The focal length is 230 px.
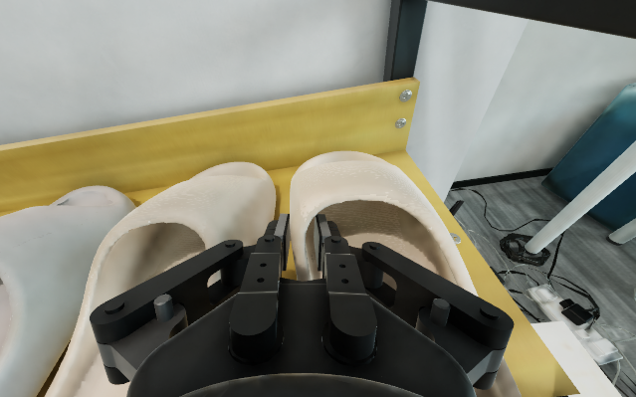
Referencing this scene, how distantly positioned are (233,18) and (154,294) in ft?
0.808

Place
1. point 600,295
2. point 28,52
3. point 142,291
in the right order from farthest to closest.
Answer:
point 600,295 → point 28,52 → point 142,291

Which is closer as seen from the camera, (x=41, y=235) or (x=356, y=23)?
(x=41, y=235)

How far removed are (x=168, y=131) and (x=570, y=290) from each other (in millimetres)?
1429

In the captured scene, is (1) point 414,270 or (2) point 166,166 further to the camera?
(2) point 166,166

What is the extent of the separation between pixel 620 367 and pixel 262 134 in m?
1.313

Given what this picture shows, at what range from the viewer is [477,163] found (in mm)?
1292

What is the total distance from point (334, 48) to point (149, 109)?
223mm

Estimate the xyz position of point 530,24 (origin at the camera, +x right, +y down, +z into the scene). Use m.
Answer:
(0.713, -0.595, 0.847)

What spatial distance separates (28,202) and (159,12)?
29.2cm

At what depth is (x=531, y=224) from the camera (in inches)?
47.37

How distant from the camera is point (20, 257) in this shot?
141mm

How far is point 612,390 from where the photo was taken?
2.185ft

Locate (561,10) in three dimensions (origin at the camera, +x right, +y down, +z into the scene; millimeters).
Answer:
(88, -69, 92)

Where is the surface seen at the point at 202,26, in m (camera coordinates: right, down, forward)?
(-0.113, -0.164, 0.212)

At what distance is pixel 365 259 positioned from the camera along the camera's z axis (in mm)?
111

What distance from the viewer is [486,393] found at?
0.363ft

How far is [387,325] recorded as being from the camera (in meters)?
0.070

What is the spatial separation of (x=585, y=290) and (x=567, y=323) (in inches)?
8.41

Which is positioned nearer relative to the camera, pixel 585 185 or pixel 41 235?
pixel 41 235

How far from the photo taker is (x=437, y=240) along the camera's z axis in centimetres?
12.7

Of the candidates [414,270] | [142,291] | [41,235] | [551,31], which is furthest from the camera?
[551,31]

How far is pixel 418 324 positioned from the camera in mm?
83
